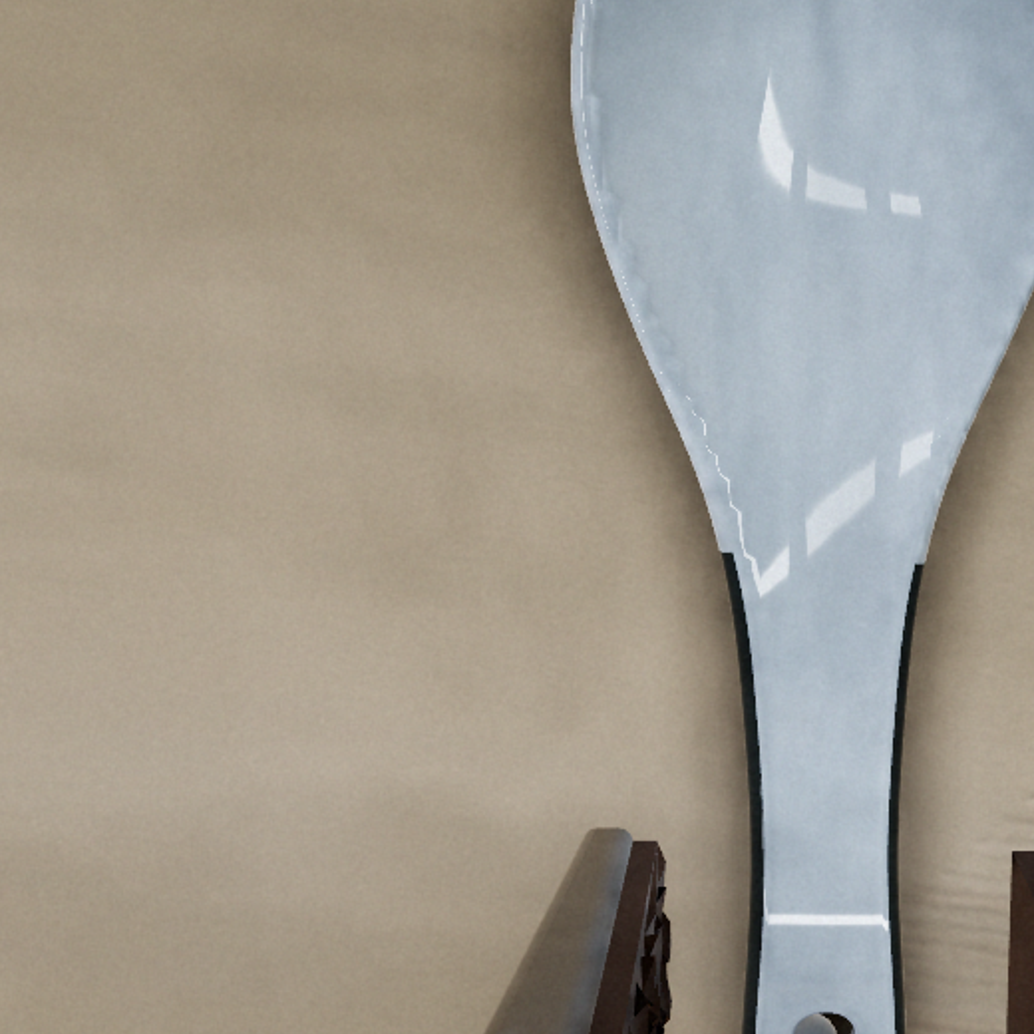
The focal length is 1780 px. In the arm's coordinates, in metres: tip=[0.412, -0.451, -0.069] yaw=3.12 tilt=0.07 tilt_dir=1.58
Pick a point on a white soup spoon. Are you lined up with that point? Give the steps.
White soup spoon: pixel (784, 144)
Spot straight below the gripper: (824, 866)
Gap right in the picture ≈ -0.004 m
Gap up in the picture ≈ 0.067 m
Picture right, in the arm's axes = (cos(yaw), sin(yaw)) = (cos(3.12), sin(3.12)) = (-1.000, 0.022)
Picture up, in the arm's axes = (-sin(yaw), cos(yaw)) = (-0.022, -1.000)
Move = gap right * picture right + gap up * picture up = -0.004 * (-1.000, 0.022) + 0.067 * (-0.022, -1.000) = (0.003, -0.067) m
Target = tip + move = (0.412, -0.451) + (0.003, -0.067) = (0.415, -0.518) m
Length of the move = sqrt(0.003^2 + (-0.067)^2) = 0.067 m
Lined up (within 0.02 m)? 0.067 >= 0.02, so no
